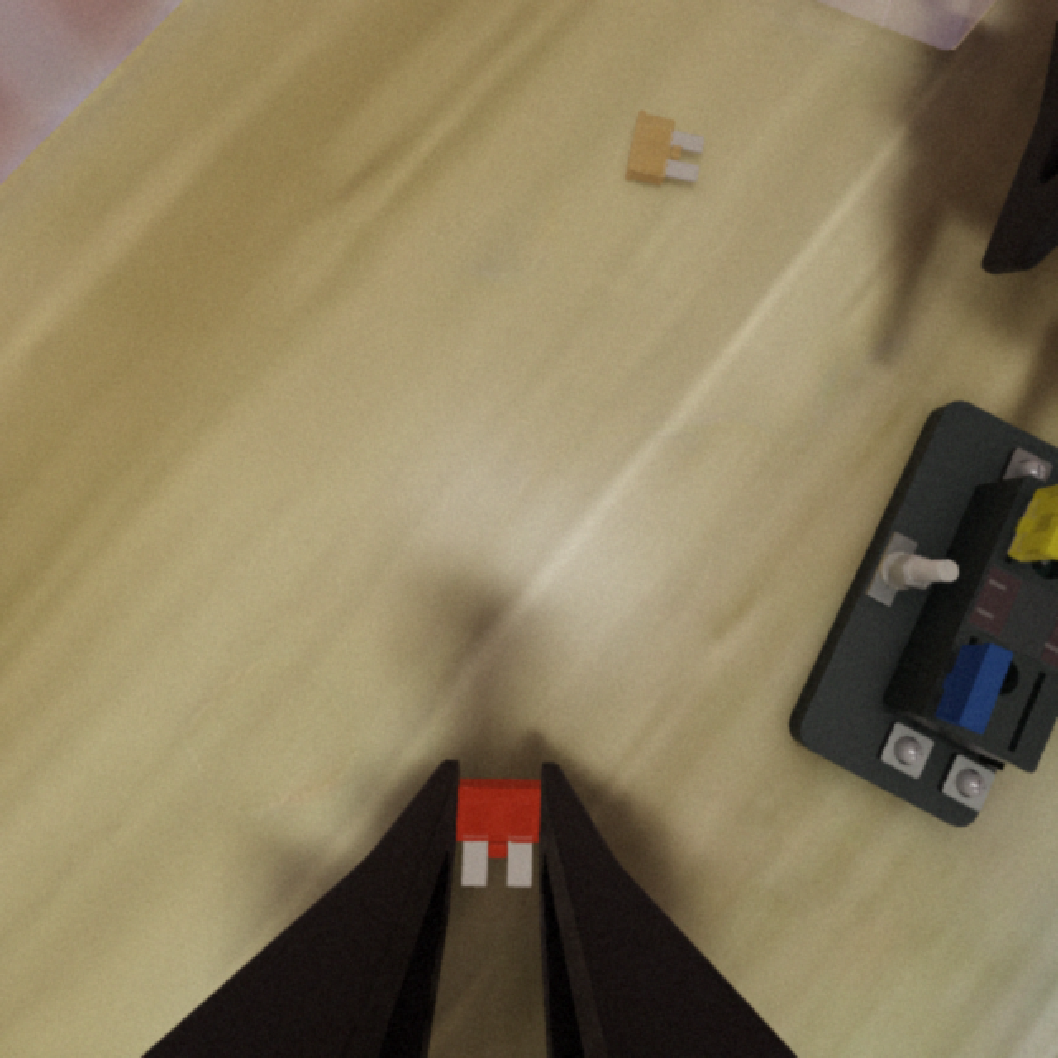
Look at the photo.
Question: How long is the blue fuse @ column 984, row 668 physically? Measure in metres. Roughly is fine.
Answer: It comes to about 0.02 m.

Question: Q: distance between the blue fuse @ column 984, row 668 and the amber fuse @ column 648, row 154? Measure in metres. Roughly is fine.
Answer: That's roughly 0.15 m.

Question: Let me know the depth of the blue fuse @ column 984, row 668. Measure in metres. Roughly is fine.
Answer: I'd estimate 0.10 m.

